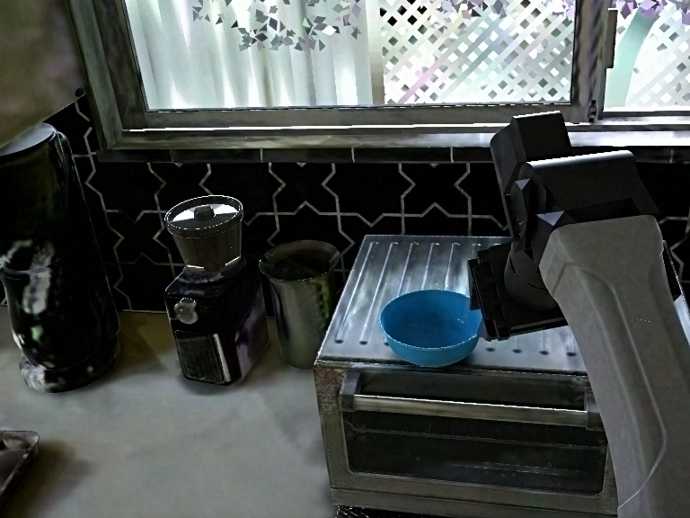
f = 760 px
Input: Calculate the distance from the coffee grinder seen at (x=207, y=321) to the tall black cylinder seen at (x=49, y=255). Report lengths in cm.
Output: 27 centimeters
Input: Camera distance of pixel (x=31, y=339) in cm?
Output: 121 centimeters
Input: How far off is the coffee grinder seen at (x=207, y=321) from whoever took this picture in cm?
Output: 117 centimeters
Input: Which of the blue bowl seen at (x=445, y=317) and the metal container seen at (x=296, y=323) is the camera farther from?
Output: the metal container
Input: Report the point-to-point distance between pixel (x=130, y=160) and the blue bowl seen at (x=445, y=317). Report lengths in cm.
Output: 67 centimeters
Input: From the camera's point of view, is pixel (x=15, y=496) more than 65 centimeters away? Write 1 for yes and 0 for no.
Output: 1
